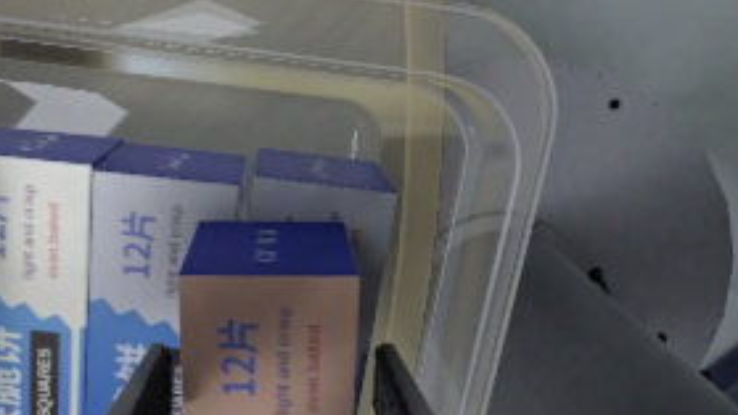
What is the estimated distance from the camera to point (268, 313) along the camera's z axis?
0.174 metres

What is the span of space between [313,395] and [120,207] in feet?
0.315

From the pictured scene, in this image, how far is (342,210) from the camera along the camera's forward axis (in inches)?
8.53

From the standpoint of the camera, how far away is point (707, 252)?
2.234ft

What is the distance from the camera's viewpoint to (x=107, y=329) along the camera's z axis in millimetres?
218

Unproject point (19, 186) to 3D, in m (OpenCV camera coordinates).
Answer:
(-0.130, -0.008, 0.194)

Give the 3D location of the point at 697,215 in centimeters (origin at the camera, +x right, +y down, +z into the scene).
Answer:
(32.9, 0.3, 66.5)

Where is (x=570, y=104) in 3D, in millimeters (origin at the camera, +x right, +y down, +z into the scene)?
(190, -106, 603)

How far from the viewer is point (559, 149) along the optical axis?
0.617 m

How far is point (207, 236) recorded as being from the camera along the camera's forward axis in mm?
194

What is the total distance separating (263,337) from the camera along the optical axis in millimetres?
176

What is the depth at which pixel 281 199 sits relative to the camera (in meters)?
0.212

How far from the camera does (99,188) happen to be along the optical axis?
19.9 centimetres
